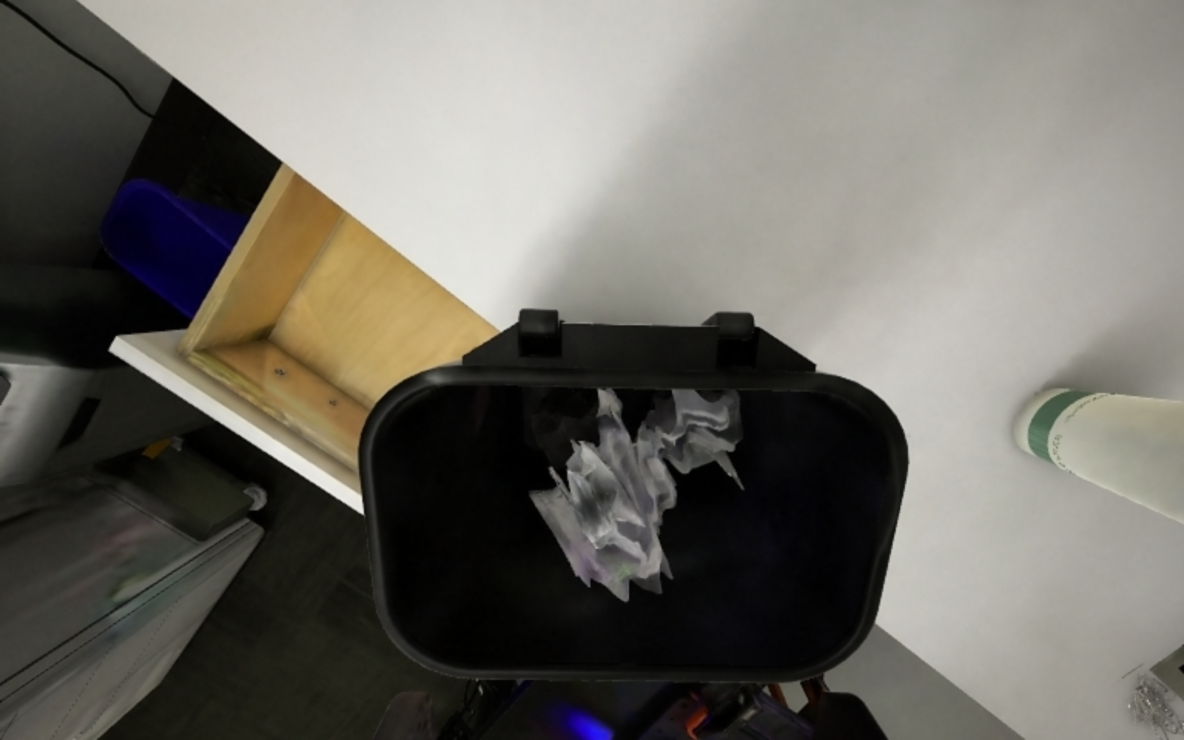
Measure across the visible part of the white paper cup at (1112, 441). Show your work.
True size: about 6.4 cm
Endpoints: (1094, 482), (1133, 396)
Size in the image = sqrt((1133 - 1094)^2 + (482 - 396)^2) = 94 px
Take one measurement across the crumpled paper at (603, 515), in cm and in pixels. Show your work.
True size: about 7.2 cm
Endpoints: (565, 554), (662, 457)
Size in the image = sqrt((662 - 565)^2 + (554 - 457)^2) = 137 px
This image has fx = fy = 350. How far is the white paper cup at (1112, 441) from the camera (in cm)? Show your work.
Distance = focal length * true size / size in the image = 350 * 6.4 / 94 = 23.8 cm
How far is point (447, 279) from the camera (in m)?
0.268
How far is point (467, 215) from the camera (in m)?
0.258
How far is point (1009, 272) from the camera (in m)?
0.266
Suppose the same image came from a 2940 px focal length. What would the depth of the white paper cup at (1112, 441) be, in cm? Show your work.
Distance = focal length * true size / size in the image = 2940 * 6.4 / 94 = 200.2 cm
